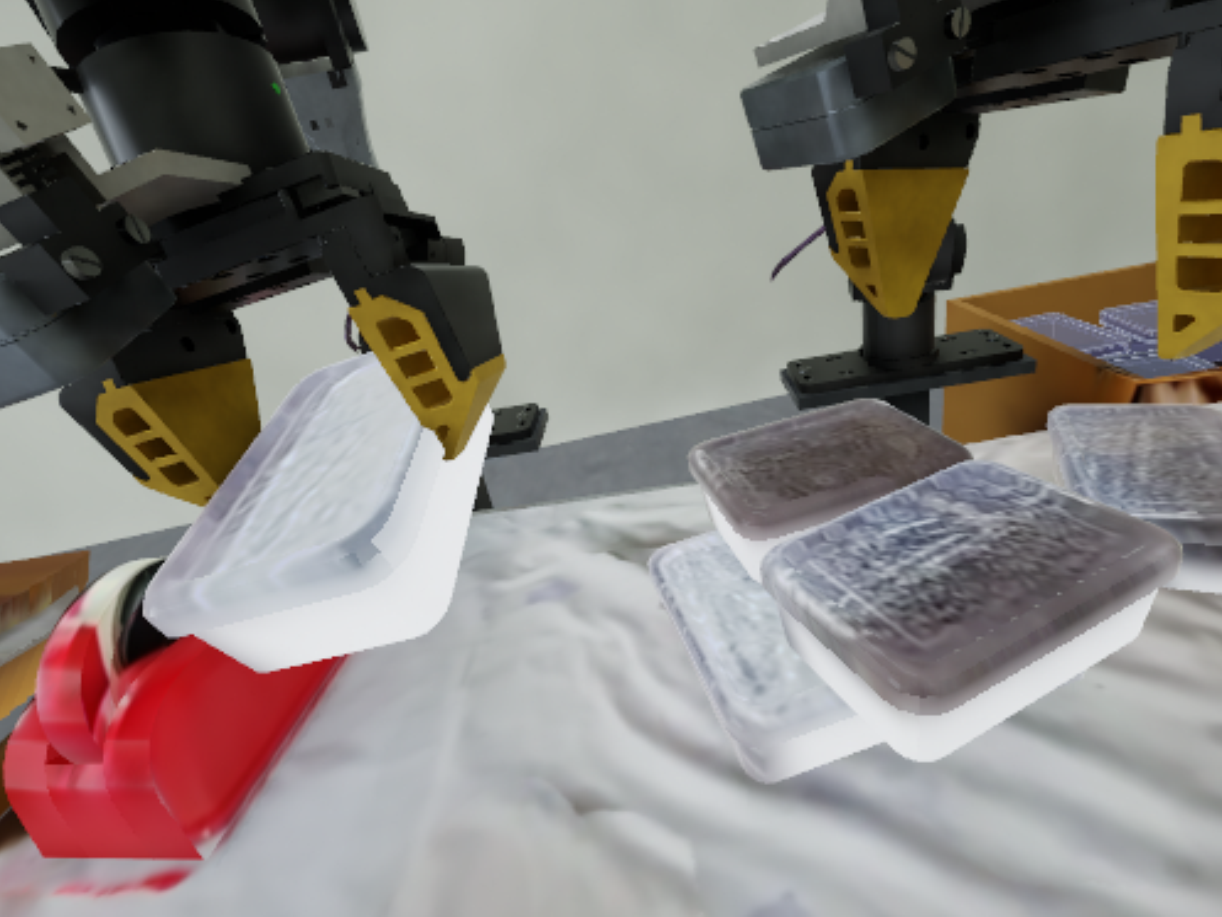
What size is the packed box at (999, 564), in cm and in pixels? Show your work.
Real size ≈ 13.3 cm
Endpoints: (819, 675), (1101, 502)
Size in pixels = √((1101 - 819)² + (675 - 502)²) = 331 px
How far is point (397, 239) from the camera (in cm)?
17.9
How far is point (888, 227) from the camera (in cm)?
24.2
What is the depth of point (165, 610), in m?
0.175
